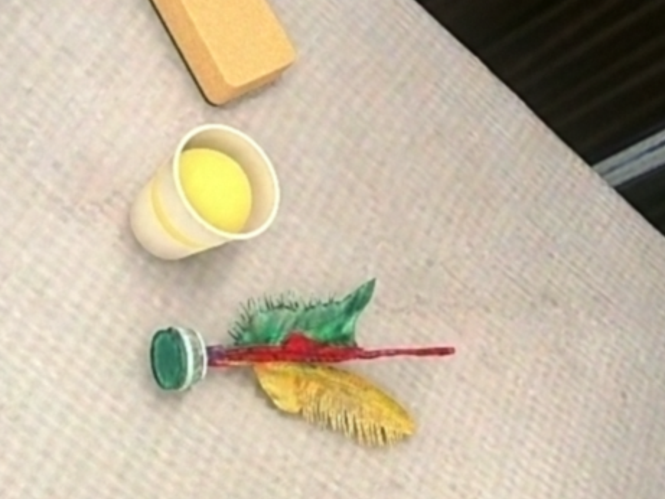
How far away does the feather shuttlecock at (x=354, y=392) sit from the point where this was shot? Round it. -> 34 inches.
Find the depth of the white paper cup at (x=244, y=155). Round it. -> 31 inches.
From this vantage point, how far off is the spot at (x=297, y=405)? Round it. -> 32 inches.
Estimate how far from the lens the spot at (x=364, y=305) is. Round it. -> 33 inches.
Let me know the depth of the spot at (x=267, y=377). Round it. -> 32 inches.
